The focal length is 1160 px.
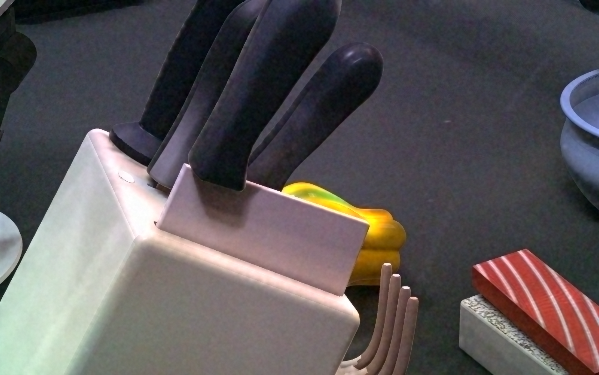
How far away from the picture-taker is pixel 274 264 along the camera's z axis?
0.925 feet

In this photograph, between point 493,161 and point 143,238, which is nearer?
point 143,238

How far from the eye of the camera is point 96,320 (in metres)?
0.27

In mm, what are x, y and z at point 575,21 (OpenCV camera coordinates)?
(195, -116, 814)

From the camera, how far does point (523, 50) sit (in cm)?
76.3

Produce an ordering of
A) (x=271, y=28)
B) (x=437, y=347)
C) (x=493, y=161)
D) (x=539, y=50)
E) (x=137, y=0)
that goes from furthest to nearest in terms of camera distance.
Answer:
(x=137, y=0) → (x=539, y=50) → (x=493, y=161) → (x=437, y=347) → (x=271, y=28)

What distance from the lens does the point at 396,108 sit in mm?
681

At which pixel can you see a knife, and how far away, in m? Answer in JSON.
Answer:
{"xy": [347, 83], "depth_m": 0.321}

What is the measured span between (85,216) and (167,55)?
4.9 centimetres

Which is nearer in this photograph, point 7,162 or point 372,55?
point 372,55

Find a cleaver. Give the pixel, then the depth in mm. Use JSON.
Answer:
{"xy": [280, 238], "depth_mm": 280}

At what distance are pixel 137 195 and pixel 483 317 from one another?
7.74 inches

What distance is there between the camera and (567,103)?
54.6 centimetres

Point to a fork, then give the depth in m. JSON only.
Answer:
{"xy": [391, 342], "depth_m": 0.296}

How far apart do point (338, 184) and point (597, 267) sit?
14.3cm

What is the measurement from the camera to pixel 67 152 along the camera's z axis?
2.096 ft

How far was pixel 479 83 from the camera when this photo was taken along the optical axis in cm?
71.4

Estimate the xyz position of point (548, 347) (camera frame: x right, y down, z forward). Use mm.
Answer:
(89, 57, 410)

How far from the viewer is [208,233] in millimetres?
272

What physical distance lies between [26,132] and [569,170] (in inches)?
12.15
